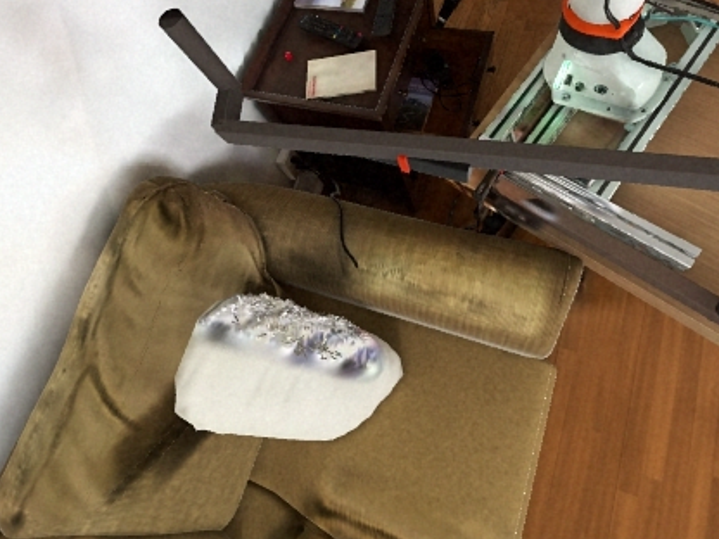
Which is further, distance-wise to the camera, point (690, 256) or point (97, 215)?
point (97, 215)

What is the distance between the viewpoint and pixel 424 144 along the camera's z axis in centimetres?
31.5

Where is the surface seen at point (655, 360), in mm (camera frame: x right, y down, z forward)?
(937, 277, 1211)

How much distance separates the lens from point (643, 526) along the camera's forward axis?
1.14 meters

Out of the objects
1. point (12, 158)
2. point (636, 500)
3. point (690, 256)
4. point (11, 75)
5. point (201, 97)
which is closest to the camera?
point (690, 256)

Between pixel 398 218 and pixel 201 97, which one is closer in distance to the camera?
pixel 398 218

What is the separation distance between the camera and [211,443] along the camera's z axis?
0.86 meters

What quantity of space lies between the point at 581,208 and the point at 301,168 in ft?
3.27

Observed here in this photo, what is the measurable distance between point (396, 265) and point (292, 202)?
28.4 centimetres

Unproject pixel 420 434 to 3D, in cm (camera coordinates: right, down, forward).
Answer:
(13.7, 34.3, 87.6)

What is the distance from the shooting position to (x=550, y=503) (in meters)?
1.22

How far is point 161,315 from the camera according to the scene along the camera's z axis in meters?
0.79

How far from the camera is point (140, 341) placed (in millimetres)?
776

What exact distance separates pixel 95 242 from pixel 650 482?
1584mm

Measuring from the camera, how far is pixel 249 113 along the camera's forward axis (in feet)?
3.84

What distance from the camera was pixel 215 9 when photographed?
947 millimetres

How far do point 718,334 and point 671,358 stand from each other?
0.76 metres
